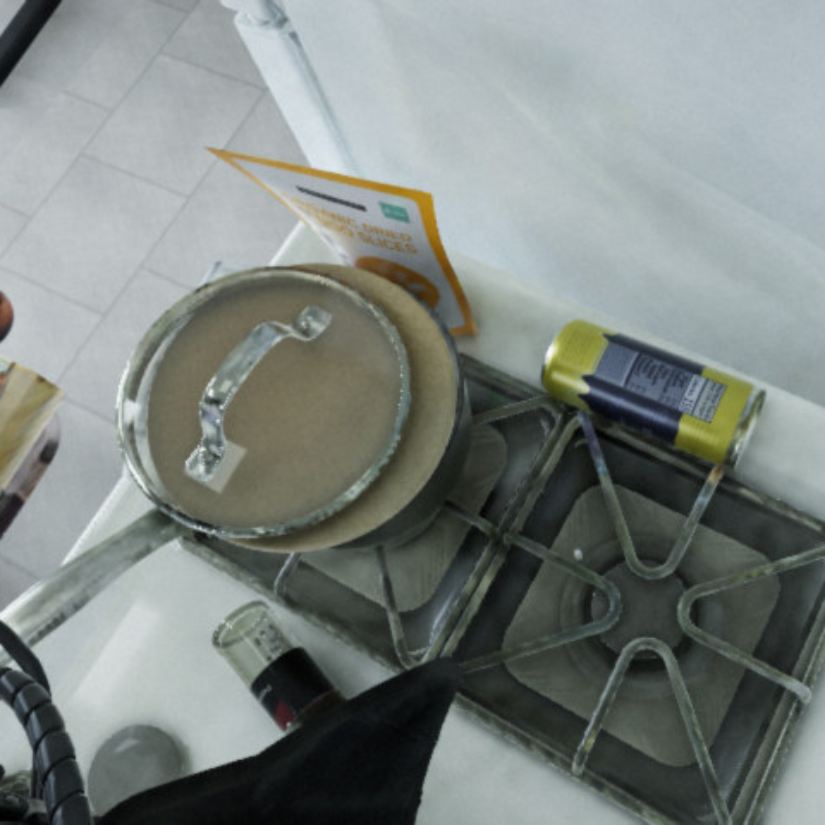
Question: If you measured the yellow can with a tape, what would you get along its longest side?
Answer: Approx. 5.7 inches.

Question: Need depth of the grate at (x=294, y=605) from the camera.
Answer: Approx. 23.8 inches.

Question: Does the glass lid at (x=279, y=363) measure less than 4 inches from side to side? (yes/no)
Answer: No.

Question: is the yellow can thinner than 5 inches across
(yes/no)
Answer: Yes.

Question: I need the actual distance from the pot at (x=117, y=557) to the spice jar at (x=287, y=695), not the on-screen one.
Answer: Approx. 5.3 inches.

